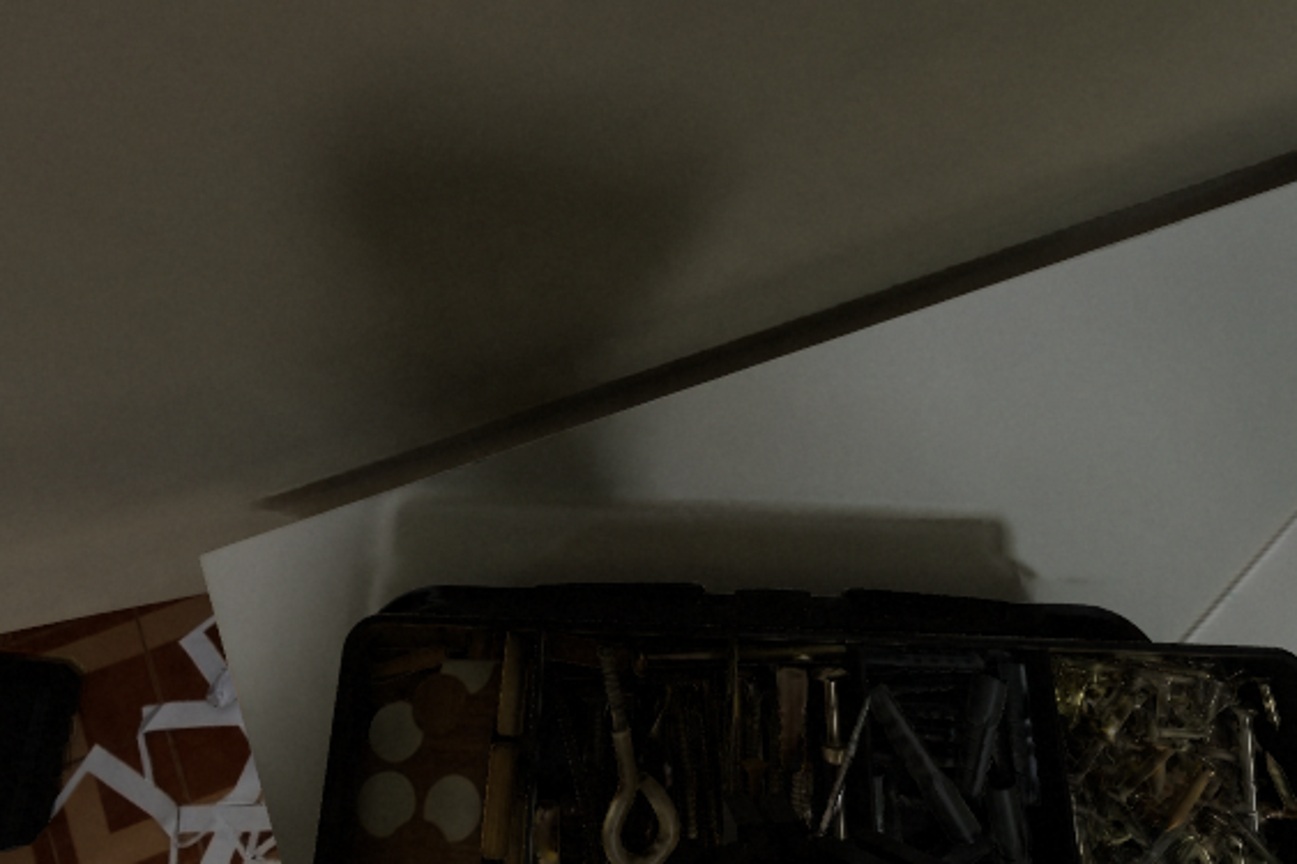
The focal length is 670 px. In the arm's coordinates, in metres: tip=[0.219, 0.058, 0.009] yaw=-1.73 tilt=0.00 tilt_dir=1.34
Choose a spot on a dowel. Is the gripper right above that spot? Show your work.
Dowel: at (514, 678)
Going straight down, the gripper lands at: (732, 791)
Offset right in the image ≈ -0.064 m
Offset up in the image ≈ 0.035 m
Image right, in the arm's axes = (cos(yaw), sin(yaw)) = (cos(-1.73), sin(-1.73)) = (-0.159, -0.987)
Image up, in the arm's axes = (-sin(yaw), cos(yaw)) = (0.987, -0.159)
Move = offset right × image right + offset up × image up = -0.064 × (-0.159, -0.987) + 0.035 × (0.987, -0.159) = (0.045, 0.058) m
Goal = tip + move = (0.219, 0.058) + (0.045, 0.058) = (0.264, 0.116) m
Length of the move = √(0.045² + 0.058²) = 0.073 m
Lined up (within 0.02 m)? 0.073 ≥ 0.02, so no
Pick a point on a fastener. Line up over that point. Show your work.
Fastener: at (678, 747)
Going straight down, the gripper lands at: (732, 791)
Offset right in the image ≈ -0.016 m
Offset up in the image ≈ 0.014 m
Image right, in the arm's axes = (cos(yaw), sin(yaw)) = (cos(-1.73), sin(-1.73)) = (-0.159, -0.987)
Image up, in the arm's axes = (-sin(yaw), cos(yaw)) = (0.987, -0.159)
Move = offset right × image right + offset up × image up = -0.016 × (-0.159, -0.987) + 0.014 × (0.987, -0.159) = (0.016, 0.014) m
Goal = tip + move = (0.219, 0.058) + (0.016, 0.014) = (0.235, 0.072) m
Length of the move = √(0.016² + 0.014²) = 0.021 m
Lined up before moving (within 0.02 m)? 0.021 ≥ 0.02, so no
